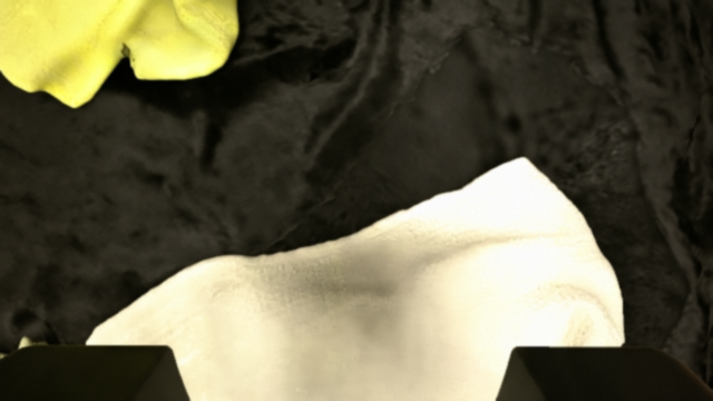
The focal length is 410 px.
> Tell me the distance from the viewpoint to the spot at (x=110, y=302).
(A) 222 mm
(B) 132 mm
(A) 222 mm
> If I drew a straight line from the spot at (x=673, y=335) to the spot at (x=369, y=56), how long would it be?
(A) 220 mm
(B) 706 mm
(C) 123 mm
(D) 394 mm
(A) 220 mm
> Quick one: depth of the spot at (x=672, y=105)?
(A) 210 mm
(B) 340 mm
(A) 210 mm
> please estimate depth for the spot at (x=253, y=260)
(A) 214 mm
(B) 110 mm
(C) 414 mm
(A) 214 mm
> Give me the range from the camera to the spot at (x=370, y=125).
(A) 115 mm
(B) 61 mm
(C) 218 mm
(D) 411 mm
(C) 218 mm
> How far is the spot at (x=388, y=76) from where the picture was taken?
(A) 128 mm
(B) 220 mm
(B) 220 mm
> Let me know the depth of the spot at (x=369, y=56).
(A) 479 mm
(B) 219 mm
(C) 1049 mm
(B) 219 mm
